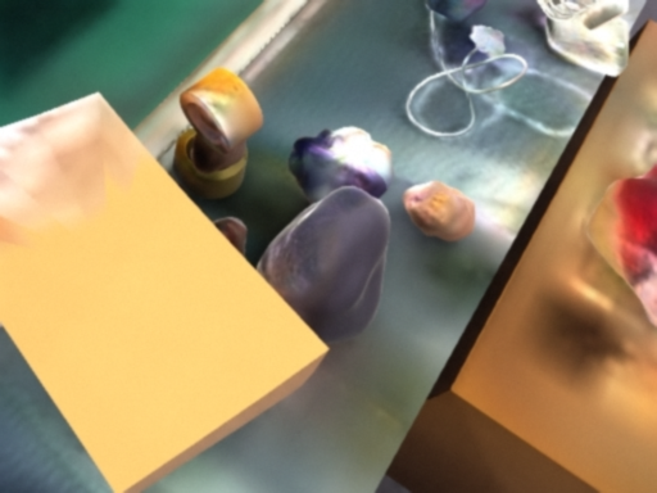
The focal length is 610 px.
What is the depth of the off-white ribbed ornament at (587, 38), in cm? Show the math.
Real size ~ 12.7 cm
Edges: (544, 38), (628, 38)
Size in the image = 628 - 544 = 84 px
Distance = focal length * real size / size in the image = 610 * 12.7 / 84 = 92.2 cm
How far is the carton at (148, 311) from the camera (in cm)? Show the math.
Real size ~ 24.2 cm
Edges: (20, 120), (230, 433)
Size in the image = sqrt((230 - 20)**2 + (433 - 120)**2) = 377 px
Distance = focal length * real size / size in the image = 610 * 24.2 / 377 = 39.2 cm
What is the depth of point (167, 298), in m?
0.372
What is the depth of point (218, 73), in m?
0.573
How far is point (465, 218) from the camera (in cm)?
69.2
